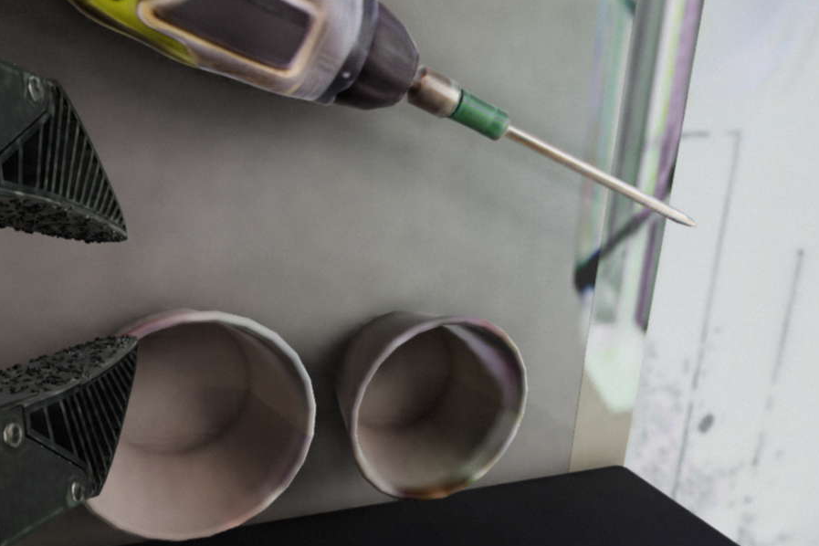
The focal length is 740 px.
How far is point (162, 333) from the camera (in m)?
0.291
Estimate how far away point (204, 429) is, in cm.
31.2
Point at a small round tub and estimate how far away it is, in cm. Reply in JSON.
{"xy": [438, 431], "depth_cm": 34.6}
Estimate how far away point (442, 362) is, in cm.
35.0
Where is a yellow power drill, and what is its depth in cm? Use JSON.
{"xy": [298, 42], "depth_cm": 23.0}
